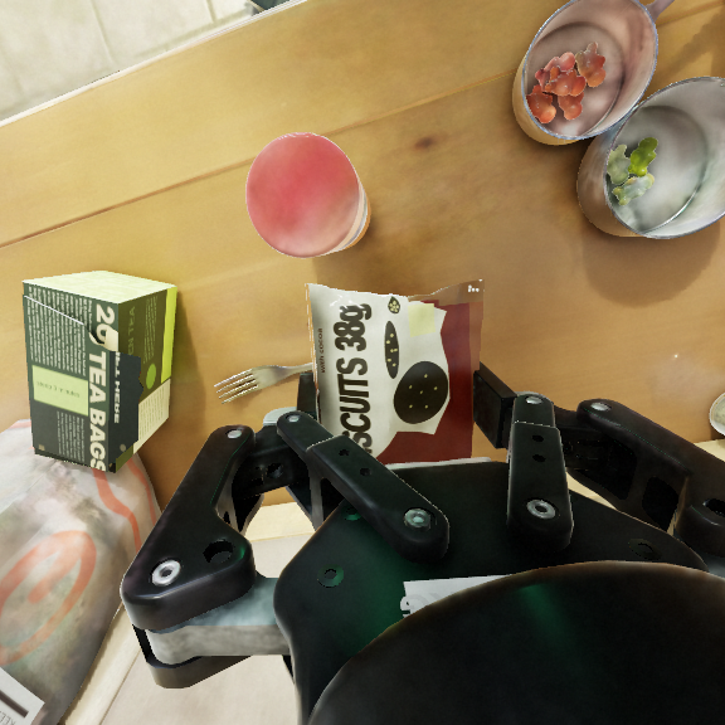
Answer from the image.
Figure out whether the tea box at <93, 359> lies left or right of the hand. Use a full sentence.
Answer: The tea box lies to the gripper's left.
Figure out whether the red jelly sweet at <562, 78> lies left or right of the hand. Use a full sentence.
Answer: The red jelly sweet at <562, 78> lies to the gripper's right.
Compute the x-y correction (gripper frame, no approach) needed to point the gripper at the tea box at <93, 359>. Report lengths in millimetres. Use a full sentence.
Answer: The in-plane displacement from the gripper axis to the tea box at <93, 359> amounts to 185 mm left and 20 mm down.
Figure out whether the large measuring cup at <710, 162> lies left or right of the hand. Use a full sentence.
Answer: The large measuring cup at <710, 162> lies to the gripper's right.
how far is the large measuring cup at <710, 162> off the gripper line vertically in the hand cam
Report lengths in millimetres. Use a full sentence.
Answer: In the tool frame, the up-or-down offset from the tool line to the large measuring cup at <710, 162> is 103 mm up.
